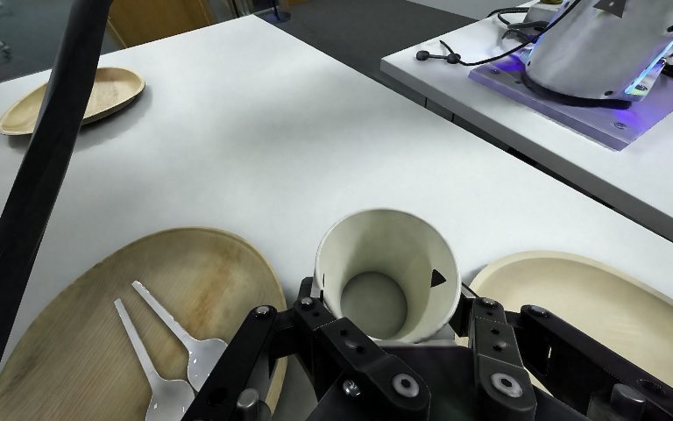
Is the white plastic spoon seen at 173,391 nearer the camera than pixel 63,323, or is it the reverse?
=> the white plastic spoon seen at 173,391
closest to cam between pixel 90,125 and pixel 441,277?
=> pixel 441,277
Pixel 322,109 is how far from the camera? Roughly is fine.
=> ~46 centimeters
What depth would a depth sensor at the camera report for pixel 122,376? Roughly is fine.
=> ~22 centimeters
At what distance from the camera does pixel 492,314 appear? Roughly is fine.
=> ~10 centimeters
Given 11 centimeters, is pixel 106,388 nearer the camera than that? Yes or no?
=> no
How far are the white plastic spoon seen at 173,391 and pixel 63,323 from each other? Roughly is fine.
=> ~14 centimeters
